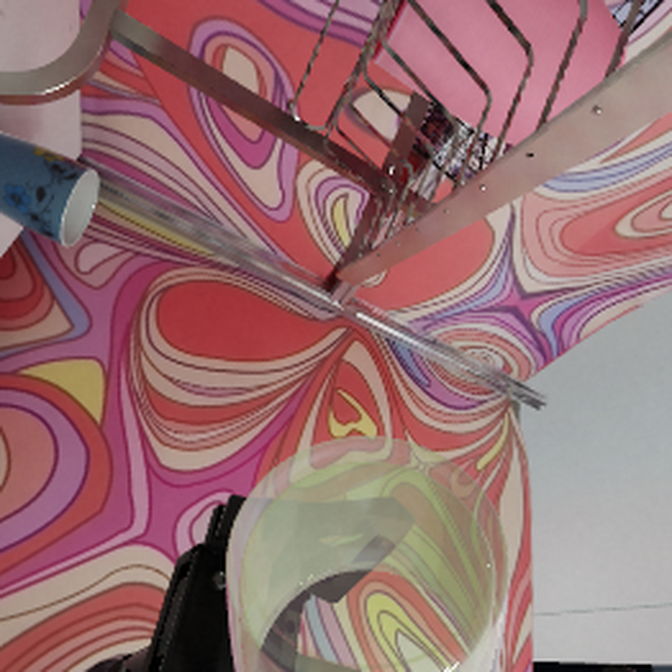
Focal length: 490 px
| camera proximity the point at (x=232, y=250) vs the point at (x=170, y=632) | the point at (x=170, y=632) |
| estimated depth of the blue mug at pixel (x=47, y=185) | 0.492 metres |
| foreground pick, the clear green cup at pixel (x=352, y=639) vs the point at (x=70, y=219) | the clear green cup at pixel (x=352, y=639) |
